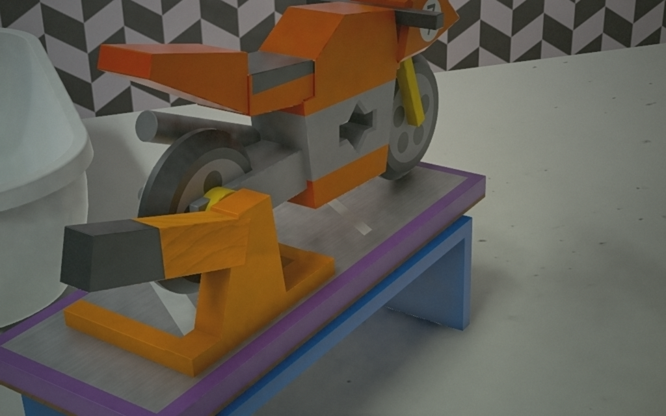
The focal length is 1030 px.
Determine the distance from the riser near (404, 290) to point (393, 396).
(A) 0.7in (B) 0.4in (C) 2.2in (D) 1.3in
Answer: C
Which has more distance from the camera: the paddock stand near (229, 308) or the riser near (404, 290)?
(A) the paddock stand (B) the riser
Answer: B
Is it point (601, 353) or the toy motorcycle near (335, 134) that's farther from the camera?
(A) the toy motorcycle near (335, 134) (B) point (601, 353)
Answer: B
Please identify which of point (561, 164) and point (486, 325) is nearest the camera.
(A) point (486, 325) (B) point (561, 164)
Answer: A
